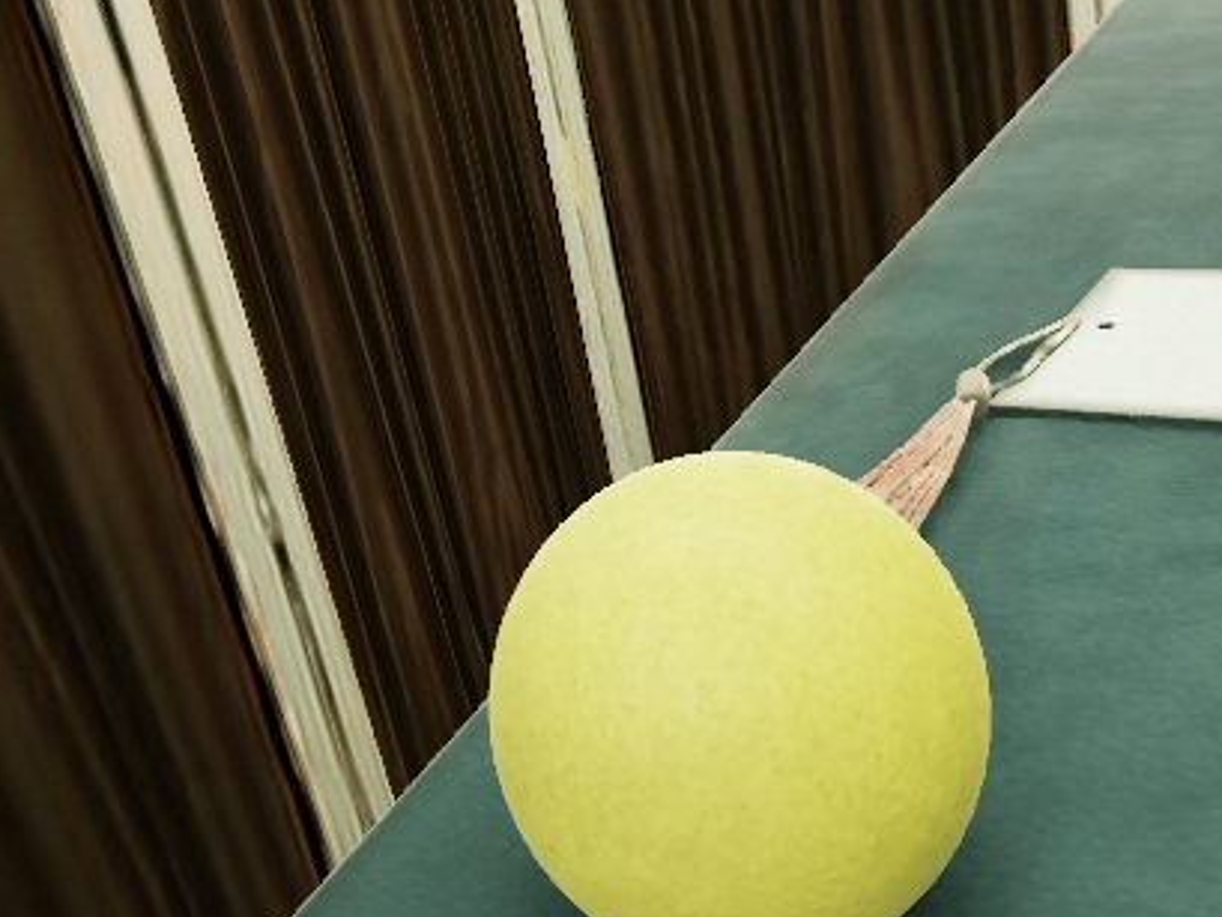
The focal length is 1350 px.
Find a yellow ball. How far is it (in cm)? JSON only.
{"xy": [676, 682], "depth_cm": 12.2}
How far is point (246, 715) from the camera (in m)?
0.703
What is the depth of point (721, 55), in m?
1.251
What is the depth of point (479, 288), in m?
1.016
